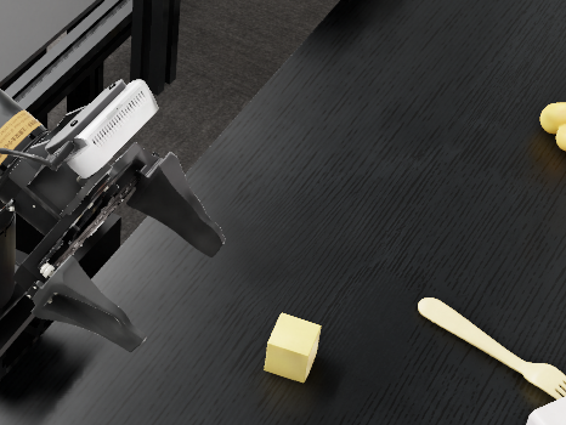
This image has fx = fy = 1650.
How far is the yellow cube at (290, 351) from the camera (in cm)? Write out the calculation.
Real size ≈ 4.7 cm
Opposite edges: (282, 376), (301, 319)
Size in the image = √((301 − 282)² + (376 − 319)²) = 60 px
Distance = focal length × real size ÷ size in the image = 1650 × 4.7 ÷ 60 = 129.2 cm
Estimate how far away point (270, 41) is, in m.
2.74
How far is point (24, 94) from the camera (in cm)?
149.9
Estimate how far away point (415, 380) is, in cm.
131.3
